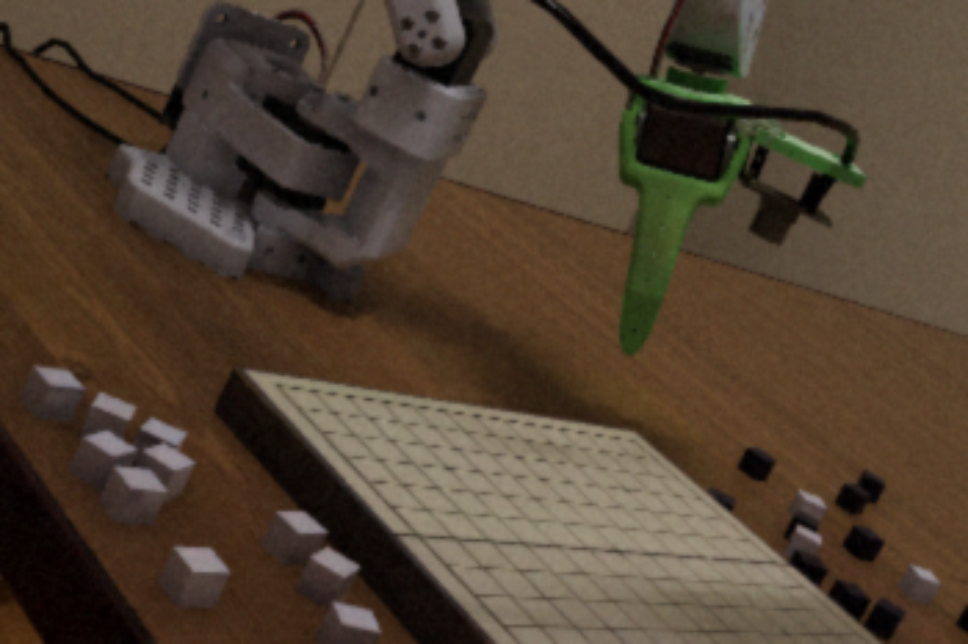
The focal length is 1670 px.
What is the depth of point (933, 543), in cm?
77.5
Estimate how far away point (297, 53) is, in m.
0.72
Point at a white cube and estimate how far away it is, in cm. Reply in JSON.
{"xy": [322, 576], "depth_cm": 43.4}
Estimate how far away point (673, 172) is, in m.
0.62
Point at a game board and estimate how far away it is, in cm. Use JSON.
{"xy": [681, 620], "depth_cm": 50.0}
